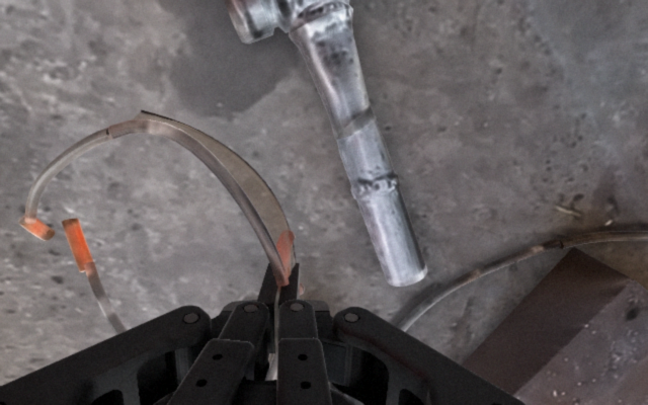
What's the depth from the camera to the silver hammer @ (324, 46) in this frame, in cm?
About 20.5 cm

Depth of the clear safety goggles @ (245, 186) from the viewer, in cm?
About 13.5 cm

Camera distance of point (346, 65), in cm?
About 21.0 cm

